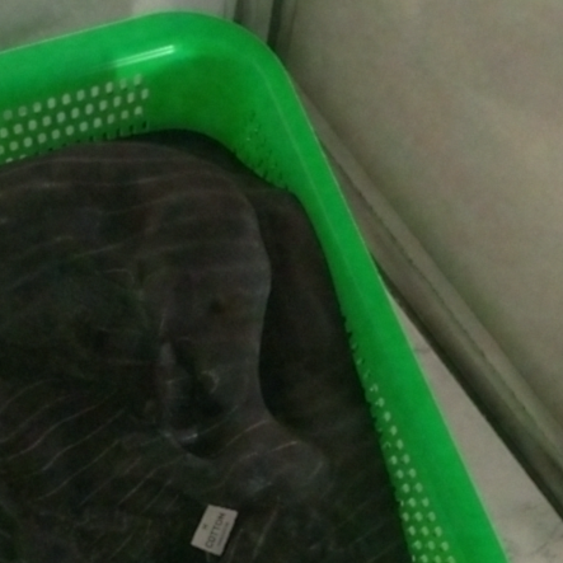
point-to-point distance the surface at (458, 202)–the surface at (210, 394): 0.236 metres
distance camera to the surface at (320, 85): 0.880 metres
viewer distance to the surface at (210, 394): 0.628 metres
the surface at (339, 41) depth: 0.828 metres
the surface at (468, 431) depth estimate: 0.757 metres
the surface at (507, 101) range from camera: 0.702 metres
